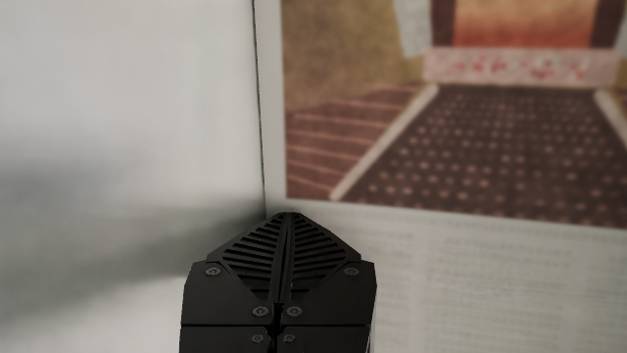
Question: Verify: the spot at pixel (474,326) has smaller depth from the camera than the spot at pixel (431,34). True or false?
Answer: False.

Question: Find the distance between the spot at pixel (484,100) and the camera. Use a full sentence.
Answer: The picture puts the spot at pixel (484,100) at a depth of 16.3 cm.

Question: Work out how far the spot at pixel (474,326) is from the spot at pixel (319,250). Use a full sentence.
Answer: Going straight from the spot at pixel (474,326) to the spot at pixel (319,250) covers 7.6 cm.

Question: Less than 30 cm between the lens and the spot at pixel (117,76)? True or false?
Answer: True.

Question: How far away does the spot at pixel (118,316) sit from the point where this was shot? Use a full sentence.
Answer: In camera coordinates, the spot at pixel (118,316) has a depth of 18.3 cm.

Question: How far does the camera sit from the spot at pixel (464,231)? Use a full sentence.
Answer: The scene depth at the spot at pixel (464,231) is 17.9 cm.

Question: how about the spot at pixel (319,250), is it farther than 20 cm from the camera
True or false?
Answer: False.

